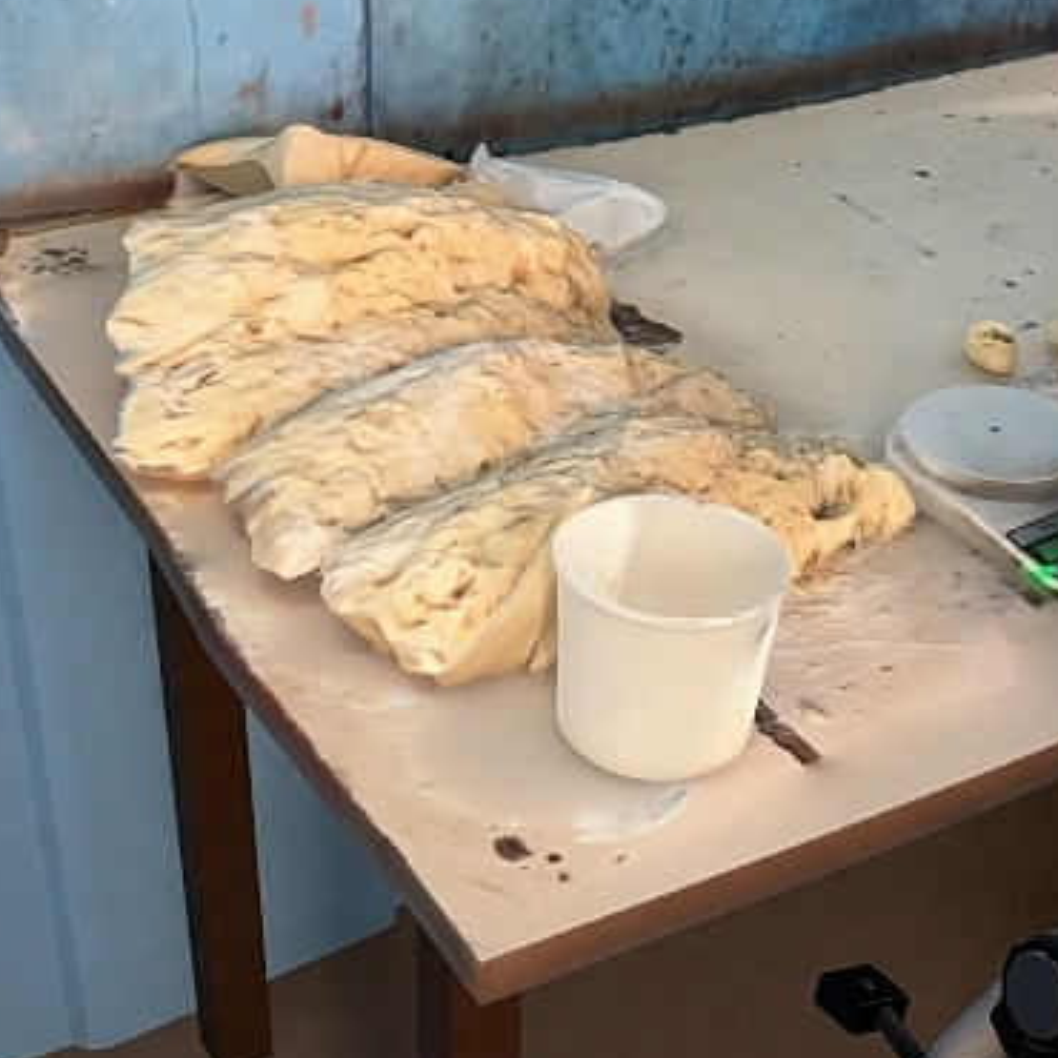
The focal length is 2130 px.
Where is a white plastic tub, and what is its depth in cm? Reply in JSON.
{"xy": [630, 664], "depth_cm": 122.1}
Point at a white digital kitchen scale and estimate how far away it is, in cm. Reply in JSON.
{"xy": [1030, 461], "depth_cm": 151.9}
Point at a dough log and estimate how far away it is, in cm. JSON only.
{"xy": [430, 607], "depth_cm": 130.8}
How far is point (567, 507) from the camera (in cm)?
128.0
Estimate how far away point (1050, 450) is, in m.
1.534
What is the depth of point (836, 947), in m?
2.480
